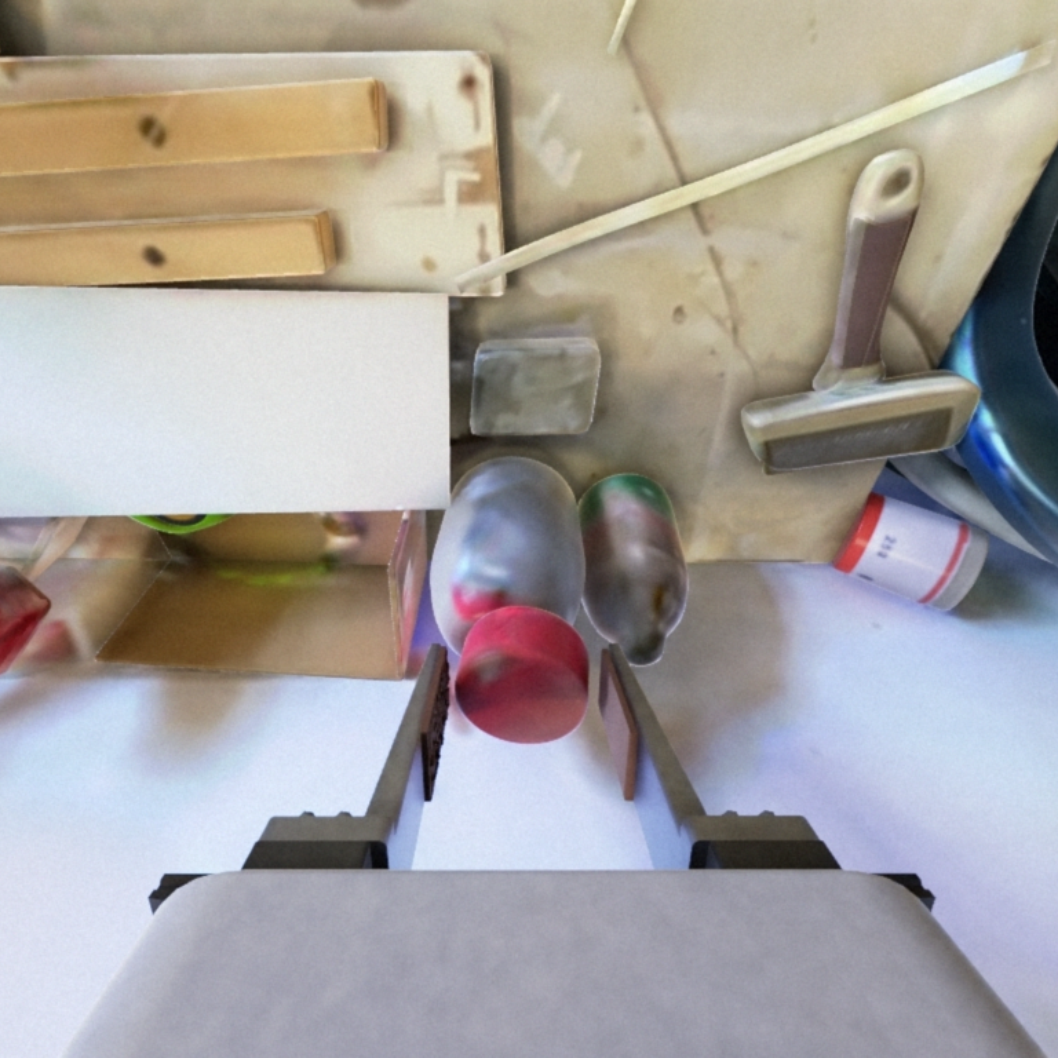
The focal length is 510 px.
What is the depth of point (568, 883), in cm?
9.0
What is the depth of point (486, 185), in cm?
19.3
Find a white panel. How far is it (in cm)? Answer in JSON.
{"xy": [81, 404], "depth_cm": 21.4}
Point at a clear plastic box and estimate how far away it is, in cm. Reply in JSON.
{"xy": [511, 404], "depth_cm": 24.3}
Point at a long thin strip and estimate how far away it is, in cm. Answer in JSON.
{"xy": [739, 174], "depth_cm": 19.9}
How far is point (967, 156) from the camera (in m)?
0.199
